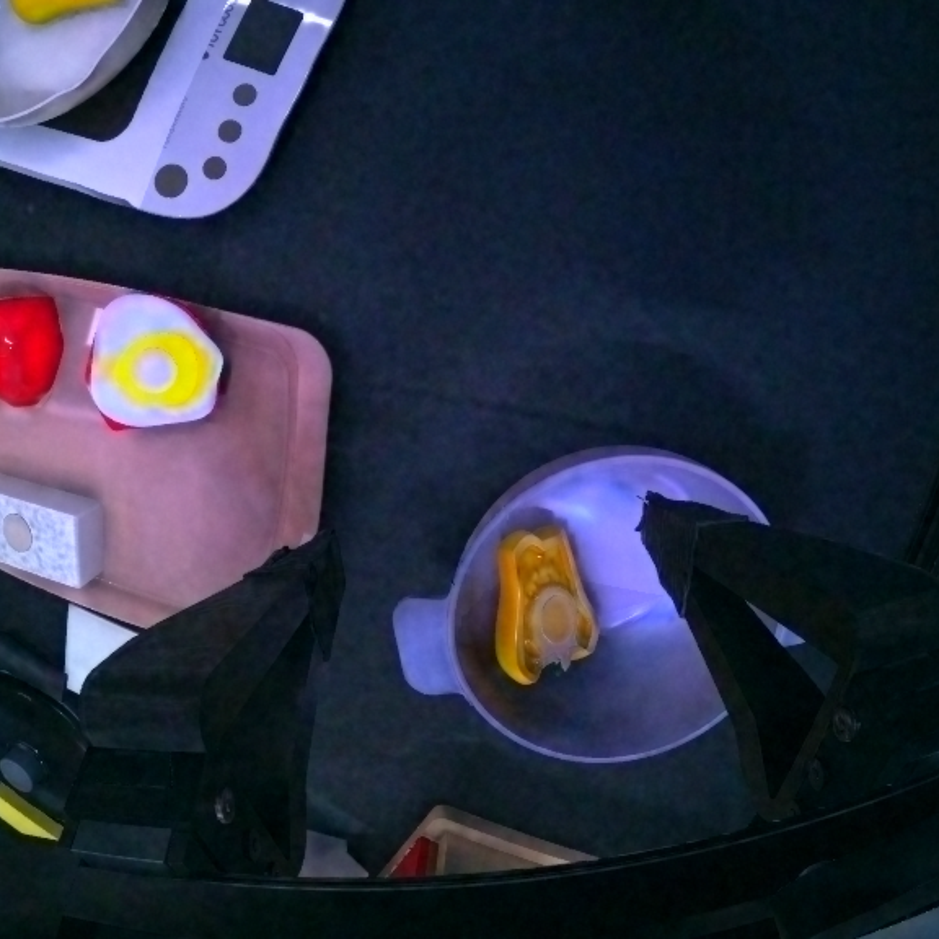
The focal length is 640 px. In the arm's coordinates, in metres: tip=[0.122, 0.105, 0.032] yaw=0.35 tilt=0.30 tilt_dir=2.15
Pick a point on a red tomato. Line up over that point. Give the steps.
Red tomato: pixel (7, 338)
Where the gripper would land: (490, 434)
Offset right in the image: about -0.197 m
Offset up in the image: about 0.065 m
Image right, in the arm's axes = (cos(yaw), sin(yaw)) = (cos(0.35), sin(0.35)) = (0.939, 0.343)
Image up, in the arm's axes = (-sin(yaw), cos(yaw)) = (-0.343, 0.939)
Move = offset right * image right + offset up * image up = -0.197 * (0.939, 0.343) + 0.065 * (-0.343, 0.939) = (-0.207, -0.007) m
Goal = tip + move = (0.122, 0.105) + (-0.207, -0.007) = (-0.085, 0.098) m
Length of the move = sqrt((-0.207)^2 + (-0.007)^2) = 0.207 m
Lined up already (within 0.02 m)? 0.207 >= 0.02, so no
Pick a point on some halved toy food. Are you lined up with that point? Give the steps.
Halved toy food: pixel (127, 383)
Where the gripper would land: (490, 434)
Offset right in the image: about -0.131 m
Offset up in the image: about 0.037 m
Image right, in the arm's axes = (cos(yaw), sin(yaw)) = (cos(0.35), sin(0.35)) = (0.939, 0.343)
Image up, in the arm's axes = (-sin(yaw), cos(yaw)) = (-0.343, 0.939)
Move = offset right * image right + offset up * image up = -0.131 * (0.939, 0.343) + 0.037 * (-0.343, 0.939) = (-0.136, -0.010) m
Goal = tip + move = (0.122, 0.105) + (-0.136, -0.010) = (-0.014, 0.095) m
Length of the move = sqrt((-0.136)^2 + (-0.010)^2) = 0.136 m
Lined up (within 0.02 m)? 0.136 >= 0.02, so no
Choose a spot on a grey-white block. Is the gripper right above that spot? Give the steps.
Grey-white block: pixel (23, 512)
Where the gripper would land: (490, 434)
Offset right in the image: about -0.209 m
Offset up in the image: about -0.012 m
Image right, in the arm's axes = (cos(yaw), sin(yaw)) = (cos(0.35), sin(0.35)) = (0.939, 0.343)
Image up, in the arm's axes = (-sin(yaw), cos(yaw)) = (-0.343, 0.939)
Move = offset right * image right + offset up * image up = -0.209 * (0.939, 0.343) + (-0.012) * (-0.343, 0.939) = (-0.192, -0.083) m
Goal = tip + move = (0.122, 0.105) + (-0.192, -0.083) = (-0.070, 0.022) m
Length of the move = sqrt((-0.192)^2 + (-0.083)^2) = 0.209 m
Lined up (within 0.02 m)? 0.209 >= 0.02, so no
